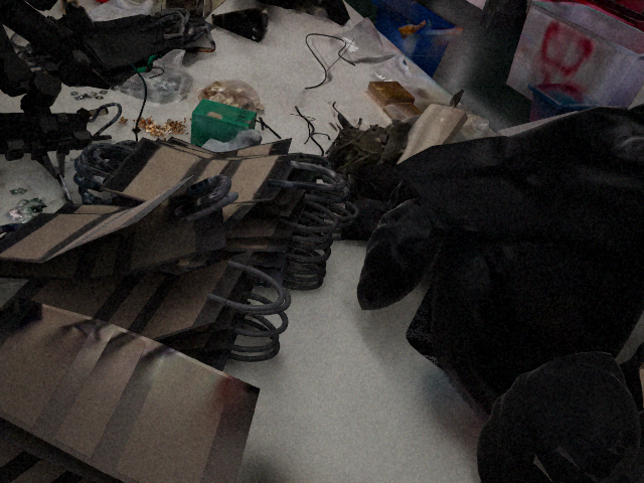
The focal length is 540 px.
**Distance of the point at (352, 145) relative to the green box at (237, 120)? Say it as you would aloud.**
Thirty-seven centimetres

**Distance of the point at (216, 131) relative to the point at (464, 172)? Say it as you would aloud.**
Seventy-four centimetres

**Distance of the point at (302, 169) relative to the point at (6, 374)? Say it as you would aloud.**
Sixty-one centimetres

